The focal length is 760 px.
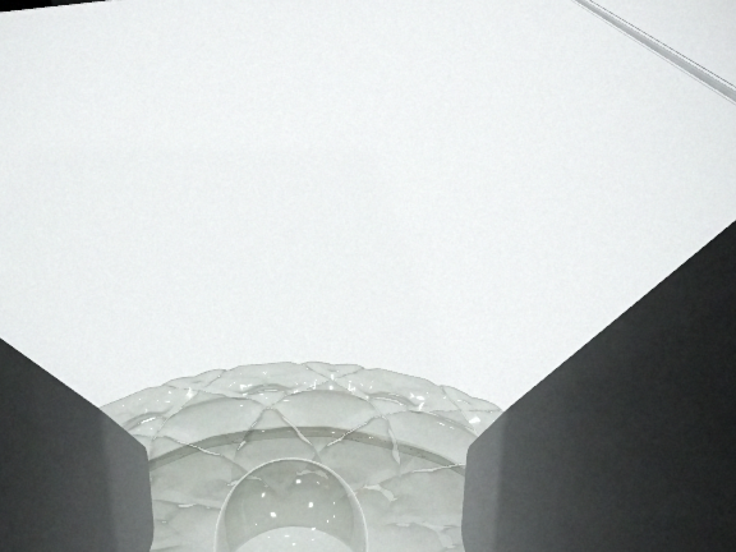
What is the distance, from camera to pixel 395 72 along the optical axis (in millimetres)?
262

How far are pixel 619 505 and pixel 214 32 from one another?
268 mm

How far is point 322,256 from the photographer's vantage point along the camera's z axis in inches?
7.23

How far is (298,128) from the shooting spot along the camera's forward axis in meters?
0.230

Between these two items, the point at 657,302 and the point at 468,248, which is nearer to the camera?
the point at 657,302

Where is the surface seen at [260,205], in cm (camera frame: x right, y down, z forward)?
(-2.8, -1.9, 19.9)

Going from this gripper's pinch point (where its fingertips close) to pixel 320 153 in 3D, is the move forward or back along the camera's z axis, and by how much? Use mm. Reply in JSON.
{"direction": "forward", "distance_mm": 135}

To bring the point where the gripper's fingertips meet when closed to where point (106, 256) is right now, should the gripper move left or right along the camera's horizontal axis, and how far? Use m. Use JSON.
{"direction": "left", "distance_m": 0.056}

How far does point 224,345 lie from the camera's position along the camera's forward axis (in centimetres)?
15.9

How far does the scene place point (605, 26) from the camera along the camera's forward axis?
299mm

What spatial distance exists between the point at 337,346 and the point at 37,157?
4.39 inches

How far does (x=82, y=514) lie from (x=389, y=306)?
4.54 inches

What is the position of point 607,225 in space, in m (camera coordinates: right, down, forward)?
(0.061, -0.013, 0.199)

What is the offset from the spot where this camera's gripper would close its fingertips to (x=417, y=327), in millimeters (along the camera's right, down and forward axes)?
(17, -12, 82)

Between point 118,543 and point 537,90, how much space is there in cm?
21.9

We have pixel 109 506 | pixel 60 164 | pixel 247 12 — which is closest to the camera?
pixel 109 506

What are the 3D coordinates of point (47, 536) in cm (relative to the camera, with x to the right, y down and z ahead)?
(-2.3, 1.9, 5.3)

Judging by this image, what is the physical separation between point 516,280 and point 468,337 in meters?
0.024

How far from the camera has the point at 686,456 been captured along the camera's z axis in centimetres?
3.7

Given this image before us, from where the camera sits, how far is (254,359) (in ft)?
0.514

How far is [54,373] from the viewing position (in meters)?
0.151

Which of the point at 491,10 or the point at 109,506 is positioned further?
the point at 491,10

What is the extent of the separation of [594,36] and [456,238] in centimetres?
14.2

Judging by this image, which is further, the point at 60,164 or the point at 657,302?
the point at 60,164

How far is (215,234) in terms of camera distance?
0.188 metres

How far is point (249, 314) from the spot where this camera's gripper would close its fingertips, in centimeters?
8.6

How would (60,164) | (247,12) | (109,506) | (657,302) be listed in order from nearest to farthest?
(657,302) < (109,506) < (60,164) < (247,12)
